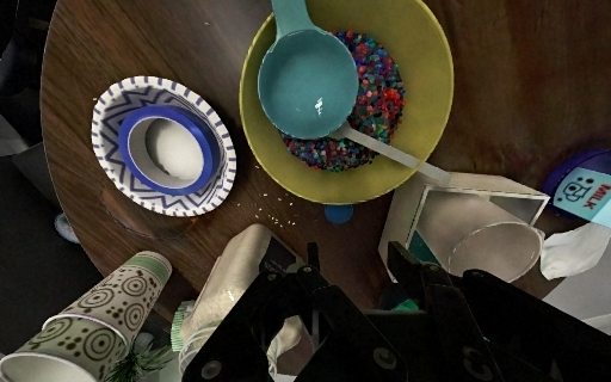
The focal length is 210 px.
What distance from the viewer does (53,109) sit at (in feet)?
0.79

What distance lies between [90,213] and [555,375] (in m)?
0.45

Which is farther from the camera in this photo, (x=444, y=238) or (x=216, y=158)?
(x=216, y=158)

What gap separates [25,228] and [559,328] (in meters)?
1.64

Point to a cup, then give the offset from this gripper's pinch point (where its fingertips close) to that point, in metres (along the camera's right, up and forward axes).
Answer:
(127, 287), offset (-0.255, -0.073, 0.101)

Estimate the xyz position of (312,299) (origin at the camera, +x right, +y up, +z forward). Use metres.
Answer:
(0.003, -0.047, 0.093)

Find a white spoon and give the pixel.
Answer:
(344, 129)

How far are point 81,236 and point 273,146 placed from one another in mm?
332

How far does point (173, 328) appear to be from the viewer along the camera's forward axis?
0.36 metres

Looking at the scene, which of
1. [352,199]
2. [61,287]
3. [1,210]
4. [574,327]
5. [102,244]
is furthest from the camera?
[61,287]

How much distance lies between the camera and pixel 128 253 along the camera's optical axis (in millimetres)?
326

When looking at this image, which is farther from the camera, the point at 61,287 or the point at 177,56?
the point at 61,287

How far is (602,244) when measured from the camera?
30.8 centimetres

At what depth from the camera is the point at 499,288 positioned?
0.316 ft

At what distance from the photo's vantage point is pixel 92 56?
221mm

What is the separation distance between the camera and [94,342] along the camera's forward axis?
0.21 m

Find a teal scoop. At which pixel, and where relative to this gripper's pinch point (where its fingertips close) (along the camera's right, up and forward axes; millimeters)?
(302, 85), offset (-38, 145, 39)

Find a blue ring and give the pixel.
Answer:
[159, 182]

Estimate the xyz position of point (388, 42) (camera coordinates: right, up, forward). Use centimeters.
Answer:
(7.4, 13.2, 19.0)

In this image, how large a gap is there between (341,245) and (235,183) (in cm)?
17.7

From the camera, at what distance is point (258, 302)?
3.47 inches
